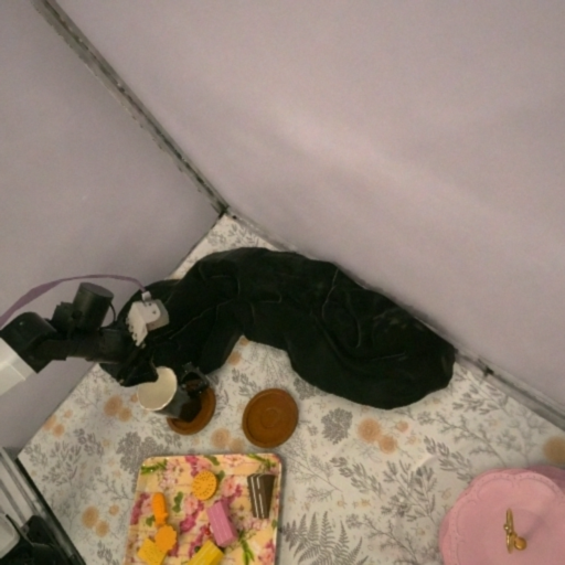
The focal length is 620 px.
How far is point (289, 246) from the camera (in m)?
1.325
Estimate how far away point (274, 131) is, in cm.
81.2
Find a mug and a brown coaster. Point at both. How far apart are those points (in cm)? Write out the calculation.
Mug: at (178, 408), depth ≈ 114.0 cm
Brown coaster: at (273, 420), depth ≈ 112.9 cm
Difference in the image plane ≈ 17.6 cm
Depth difference = 114.0 − 112.9 = 1.1 cm
Total distance = √(difference in the image plane² + depth difference²) = √(17.6² + 1.1²) = 17.6 cm
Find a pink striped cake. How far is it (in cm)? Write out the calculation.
Location: (226, 529)
Edges: (205, 530), (232, 520)
Size in the image = √((232 − 205)² + (530 − 520)²) = 29 px
Actual size ≈ 5.1 cm
Distance = focal length × actual size ÷ size in the image = 620 × 5.1 ÷ 29 = 109.0 cm
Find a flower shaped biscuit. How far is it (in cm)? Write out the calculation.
Location: (162, 539)
Edges: (166, 525), (166, 552)
Size in the image = 552 − 525 = 27 px
Actual size ≈ 4.5 cm
Distance = focal length × actual size ÷ size in the image = 620 × 4.5 ÷ 27 = 103.3 cm
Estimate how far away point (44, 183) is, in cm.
116.7
